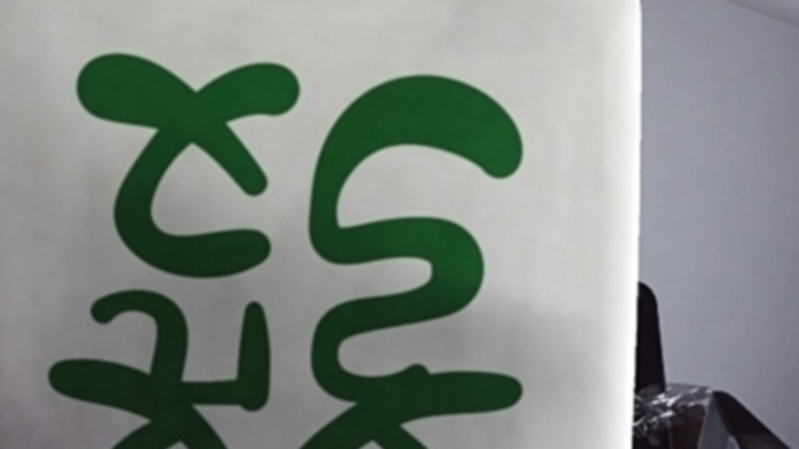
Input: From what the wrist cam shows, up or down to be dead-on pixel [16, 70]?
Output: Go up.
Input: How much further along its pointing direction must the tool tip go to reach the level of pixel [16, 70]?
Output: Looks like 1 inch.
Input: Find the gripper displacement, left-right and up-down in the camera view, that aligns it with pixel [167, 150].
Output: The offset is 1 inch left and 1 inch up.
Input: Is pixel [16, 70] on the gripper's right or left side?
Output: Left.
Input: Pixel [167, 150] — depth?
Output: The camera is 4 inches from pixel [167, 150].
